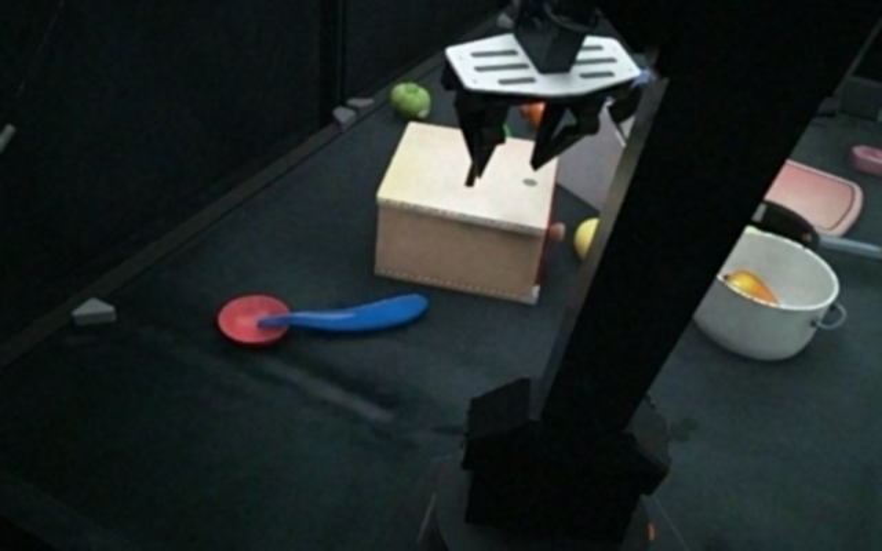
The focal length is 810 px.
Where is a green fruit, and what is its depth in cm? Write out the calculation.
Position in the image: (414, 109)
Edges: (394, 88), (427, 112)
Span in pixels = sqrt((427 - 394)**2 + (112 - 88)**2) = 41 px
Actual span ~ 4.9 cm
Depth = focal length * actual span / span in pixels = 810 * 4.9 / 41 = 96.8 cm
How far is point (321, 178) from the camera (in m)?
0.861
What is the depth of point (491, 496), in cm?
43.3
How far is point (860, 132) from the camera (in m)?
1.094
